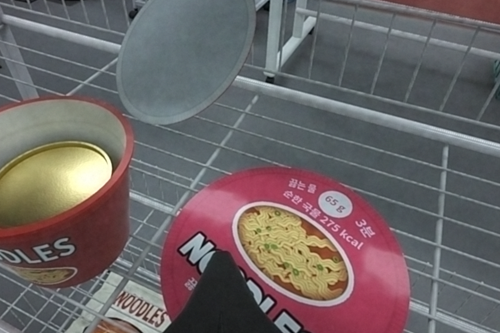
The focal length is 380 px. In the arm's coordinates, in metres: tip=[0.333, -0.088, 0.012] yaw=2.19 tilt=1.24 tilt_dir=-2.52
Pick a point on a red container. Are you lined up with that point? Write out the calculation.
Red container: pixel (53, 254)
Going straight down, the gripper lands at: (223, 309)
Offset right in the picture ≈ -0.079 m
Offset up in the picture ≈ 0.042 m
Picture right, in the arm's axes = (cos(yaw), sin(yaw)) = (cos(2.19), sin(2.19)) = (-0.580, 0.814)
Picture up, in the arm's axes = (-sin(yaw), cos(yaw)) = (-0.814, -0.580)
Move = offset right × picture right + offset up × picture up = -0.079 × (-0.580, 0.814) + 0.042 × (-0.814, -0.580) = (0.012, -0.089) m
Target = tip + move = (0.333, -0.088) + (0.012, -0.089) = (0.345, -0.177) m
Distance to move = √(0.012² + (-0.089)²) = 0.090 m
Lined up (within 0.02 m)? 0.090 ≥ 0.02, so no
